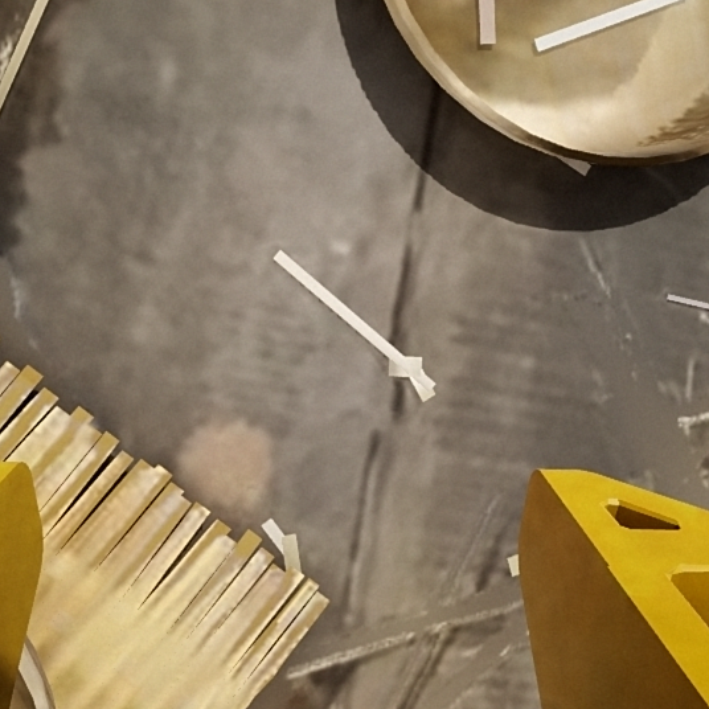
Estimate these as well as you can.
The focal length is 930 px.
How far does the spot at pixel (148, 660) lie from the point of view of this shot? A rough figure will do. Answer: roughly 0.27 meters
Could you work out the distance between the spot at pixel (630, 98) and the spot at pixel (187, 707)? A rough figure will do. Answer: roughly 0.23 meters
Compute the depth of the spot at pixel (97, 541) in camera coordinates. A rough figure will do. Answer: roughly 0.26 meters
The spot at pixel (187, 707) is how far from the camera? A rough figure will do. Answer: roughly 0.28 meters
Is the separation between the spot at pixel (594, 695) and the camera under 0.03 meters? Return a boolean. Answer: false
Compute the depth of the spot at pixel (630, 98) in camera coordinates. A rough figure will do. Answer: roughly 0.29 meters
